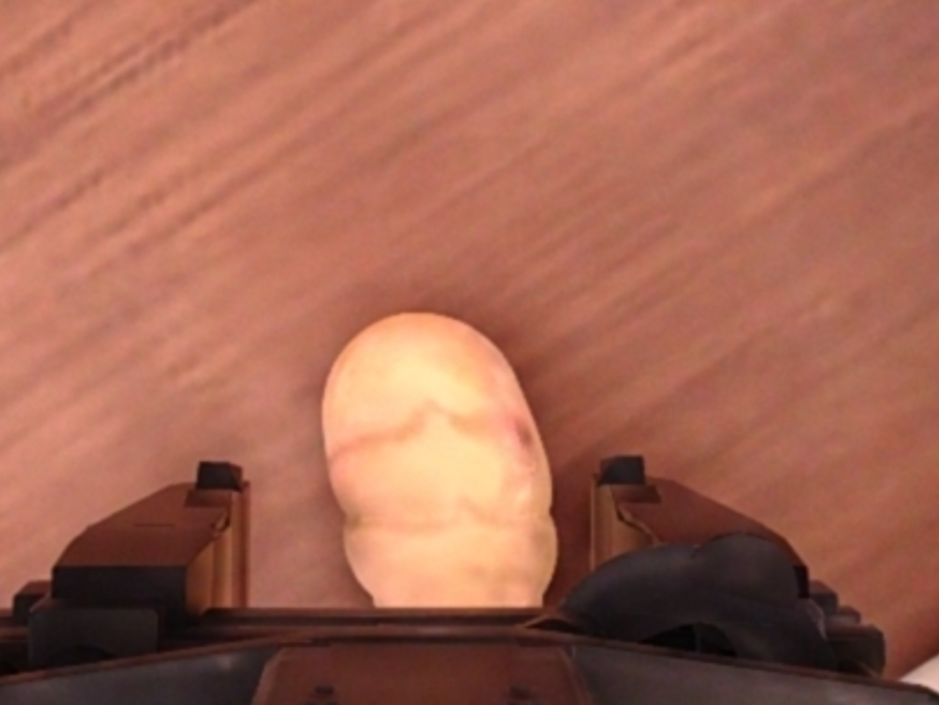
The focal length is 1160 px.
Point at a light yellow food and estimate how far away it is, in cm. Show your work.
Location: (434, 406)
Edge pixels: (329, 473), (544, 453)
Size in pixels = sqrt((544 - 329)^2 + (473 - 453)^2) = 216 px
Actual size: about 3.1 cm
Distance = focal length * actual size / size in pixels = 1160 * 3.1 / 216 = 16.6 cm
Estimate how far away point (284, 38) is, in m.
0.170
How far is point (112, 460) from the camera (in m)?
0.180
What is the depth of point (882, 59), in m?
0.172
